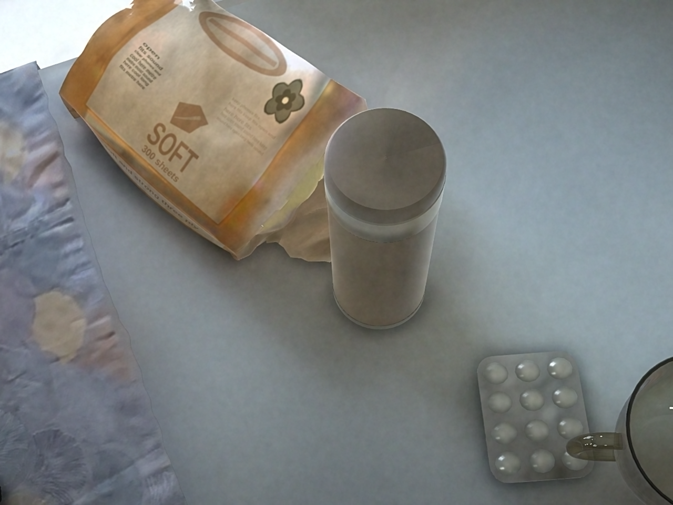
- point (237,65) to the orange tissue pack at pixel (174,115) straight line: 62 mm
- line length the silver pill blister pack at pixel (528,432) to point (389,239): 199 mm
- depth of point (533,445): 643 mm
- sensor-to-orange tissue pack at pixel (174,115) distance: 711 mm
